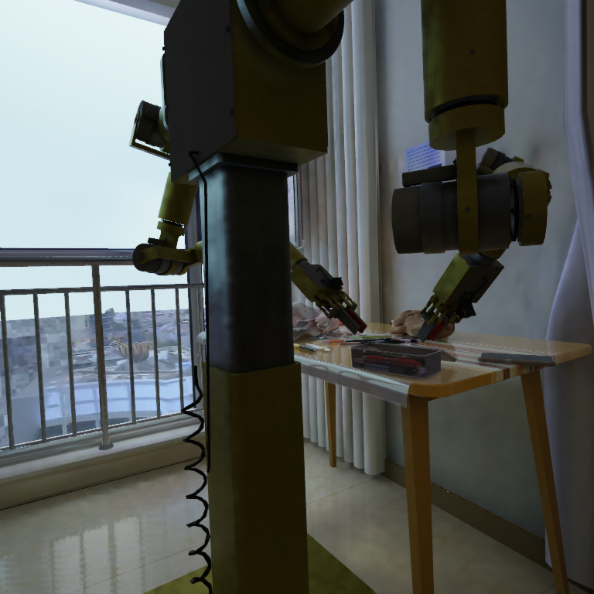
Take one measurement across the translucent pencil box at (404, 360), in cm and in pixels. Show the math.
Physical size ≈ 19.2 cm
Edges: (351, 355), (440, 364)
Size in pixels = √((440 - 351)² + (364 - 355)²) = 89 px
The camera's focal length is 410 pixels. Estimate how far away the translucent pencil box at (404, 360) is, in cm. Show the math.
Distance from the camera = focal length × physical size / size in pixels = 410 × 19.2 / 89 = 88.4 cm
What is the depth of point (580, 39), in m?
1.009
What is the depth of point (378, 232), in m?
1.873
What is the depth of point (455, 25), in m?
0.393
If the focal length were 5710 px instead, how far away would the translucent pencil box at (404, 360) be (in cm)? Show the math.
Distance from the camera = focal length × physical size / size in pixels = 5710 × 19.2 / 89 = 1231.8 cm
